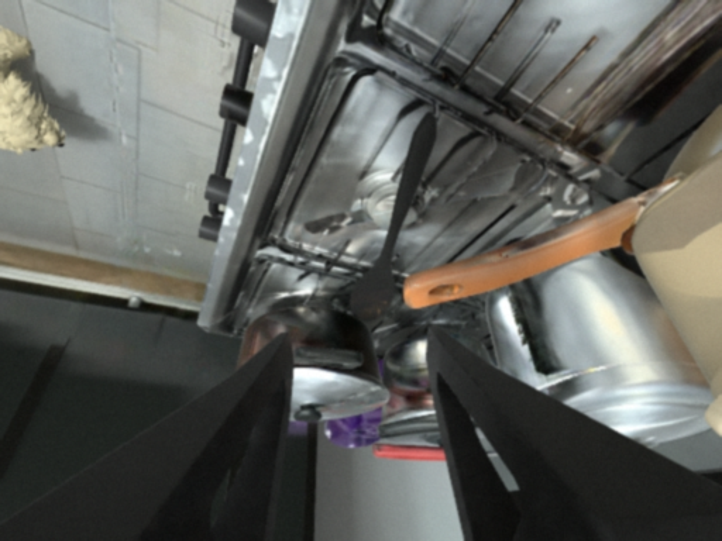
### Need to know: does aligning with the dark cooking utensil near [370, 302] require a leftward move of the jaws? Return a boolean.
False

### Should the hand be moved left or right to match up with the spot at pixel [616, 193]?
Pretty sure it's right.

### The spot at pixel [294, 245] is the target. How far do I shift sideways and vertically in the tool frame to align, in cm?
The alignment correction needed for the spot at pixel [294, 245] in the end effector's frame is 7.3cm to the left and 10.7cm down.

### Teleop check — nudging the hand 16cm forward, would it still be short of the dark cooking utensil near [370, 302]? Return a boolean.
True

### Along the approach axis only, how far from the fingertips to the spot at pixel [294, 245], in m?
Roughly 0.307m.

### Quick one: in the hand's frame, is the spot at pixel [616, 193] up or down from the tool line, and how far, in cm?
The up/down offset of the spot at pixel [616, 193] from the tool axis, in gripper coordinates, is 3.5cm down.

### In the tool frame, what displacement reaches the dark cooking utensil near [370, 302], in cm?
Move 2.2cm to the right, 18.1cm down and 28.8cm forward.

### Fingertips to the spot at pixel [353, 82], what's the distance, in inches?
Around 8.4in, I'd say.

